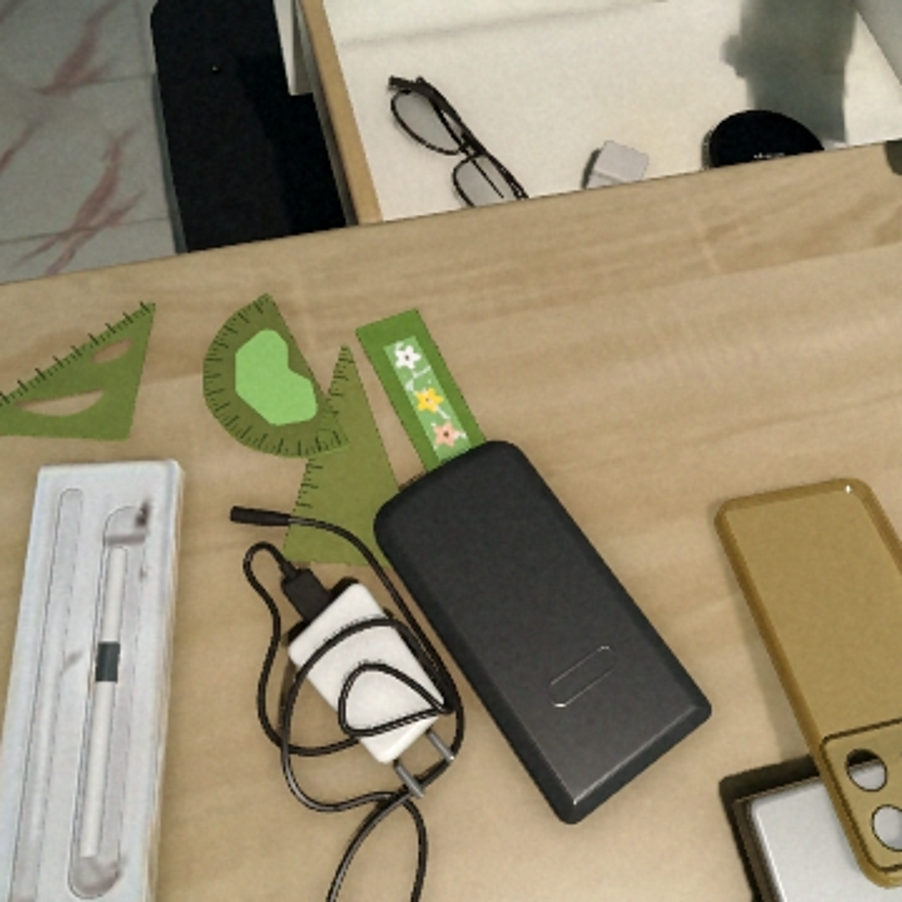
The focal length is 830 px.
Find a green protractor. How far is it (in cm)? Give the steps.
Location: (246, 364)
Edges: (217, 418), (309, 368)
Apparent span = √((309 − 217)² + (418 − 368)²) = 105 px
True span ≈ 4.9 cm
Depth = focal length × true span / apparent span = 830 × 4.9 / 105 = 38.7 cm
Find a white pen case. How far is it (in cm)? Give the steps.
Location: (114, 732)
Edges: (10, 675), (170, 686)
Apparent span = √((170 − 10)² + (686 − 675)²) = 160 px
True span ≈ 6.2 cm
Depth = focal length × true span / apparent span = 830 × 6.2 / 160 = 32.2 cm
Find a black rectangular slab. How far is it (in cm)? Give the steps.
Location: (499, 605)
Edges: (422, 476), (642, 771)
Apparent span = √((642 − 422)² + (771 − 476)²) = 368 px
True span ≈ 15.5 cm
Depth = focal length × true span / apparent span = 830 × 15.5 / 368 = 35.0 cm
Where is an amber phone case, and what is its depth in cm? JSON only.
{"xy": [815, 565], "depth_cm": 38.4}
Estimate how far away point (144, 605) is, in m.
0.346
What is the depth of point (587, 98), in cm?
62.0
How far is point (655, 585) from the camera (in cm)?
38.3
